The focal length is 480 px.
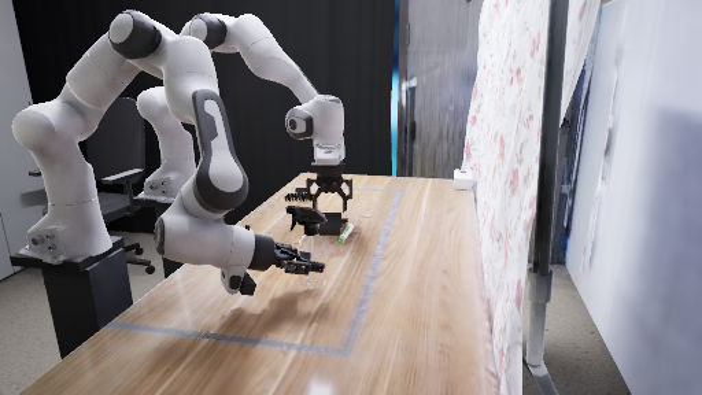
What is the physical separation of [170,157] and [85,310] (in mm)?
595

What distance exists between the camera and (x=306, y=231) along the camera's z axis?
102.1 centimetres

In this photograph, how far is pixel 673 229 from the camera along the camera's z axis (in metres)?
1.71

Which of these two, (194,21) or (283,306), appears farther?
(194,21)

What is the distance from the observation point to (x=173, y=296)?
1.05 metres

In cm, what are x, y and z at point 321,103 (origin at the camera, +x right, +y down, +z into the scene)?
(-8.1, -25.7, 130.3)

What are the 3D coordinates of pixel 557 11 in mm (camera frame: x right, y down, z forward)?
(206, -185, 474)

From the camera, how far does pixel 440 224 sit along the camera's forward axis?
1.48 m

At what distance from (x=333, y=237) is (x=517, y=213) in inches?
26.36

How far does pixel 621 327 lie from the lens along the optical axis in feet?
7.04

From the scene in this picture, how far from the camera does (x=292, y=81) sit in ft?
4.78

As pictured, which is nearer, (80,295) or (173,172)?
(80,295)

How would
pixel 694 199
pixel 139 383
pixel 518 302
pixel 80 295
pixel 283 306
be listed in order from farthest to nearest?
pixel 694 199
pixel 80 295
pixel 283 306
pixel 139 383
pixel 518 302

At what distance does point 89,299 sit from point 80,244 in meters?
0.14

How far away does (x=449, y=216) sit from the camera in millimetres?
1550

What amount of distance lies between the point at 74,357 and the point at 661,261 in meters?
1.91

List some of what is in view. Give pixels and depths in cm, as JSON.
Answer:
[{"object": "black spray cap", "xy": [300, 214], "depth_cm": 102.1}, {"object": "clear spray bottle", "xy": [306, 251], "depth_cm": 101.8}]

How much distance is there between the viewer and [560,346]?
2.33 m
